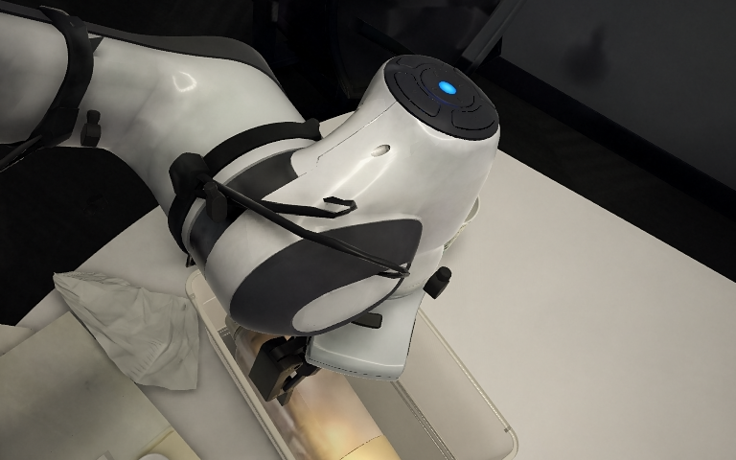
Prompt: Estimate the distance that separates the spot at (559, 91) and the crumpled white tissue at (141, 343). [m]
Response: Approximately 1.72 meters

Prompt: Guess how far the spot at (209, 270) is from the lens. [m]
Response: Approximately 0.33 meters

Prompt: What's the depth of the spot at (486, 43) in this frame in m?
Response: Approximately 1.36 meters

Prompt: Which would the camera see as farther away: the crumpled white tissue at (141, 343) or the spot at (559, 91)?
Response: The spot at (559, 91)

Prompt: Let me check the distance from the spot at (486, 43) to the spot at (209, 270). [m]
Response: Approximately 1.15 meters

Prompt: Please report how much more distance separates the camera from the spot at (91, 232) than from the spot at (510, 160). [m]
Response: Approximately 0.61 meters

